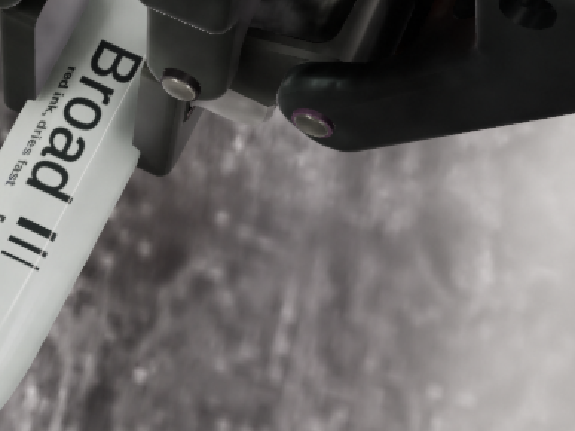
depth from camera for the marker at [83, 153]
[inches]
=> approx. 8.1 inches
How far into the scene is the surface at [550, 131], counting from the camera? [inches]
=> approx. 12.5 inches
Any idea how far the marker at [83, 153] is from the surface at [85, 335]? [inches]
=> approx. 3.4 inches
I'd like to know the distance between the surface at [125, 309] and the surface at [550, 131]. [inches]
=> approx. 4.2 inches
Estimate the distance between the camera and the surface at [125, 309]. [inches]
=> approx. 11.3 inches
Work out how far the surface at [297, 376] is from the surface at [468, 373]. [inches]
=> approx. 1.5 inches
